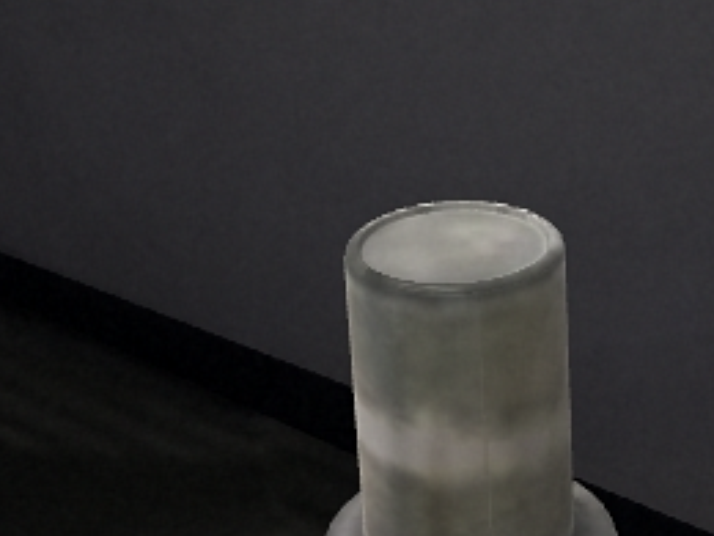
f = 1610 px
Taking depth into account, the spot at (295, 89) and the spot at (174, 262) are 36 cm apart.
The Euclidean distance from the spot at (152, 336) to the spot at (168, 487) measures 29 cm.
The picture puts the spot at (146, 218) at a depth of 196 cm.
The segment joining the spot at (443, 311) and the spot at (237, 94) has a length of 164 cm.
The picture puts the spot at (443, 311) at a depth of 13 cm.
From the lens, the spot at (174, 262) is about 196 cm away.
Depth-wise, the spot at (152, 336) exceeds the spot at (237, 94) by 28 cm.
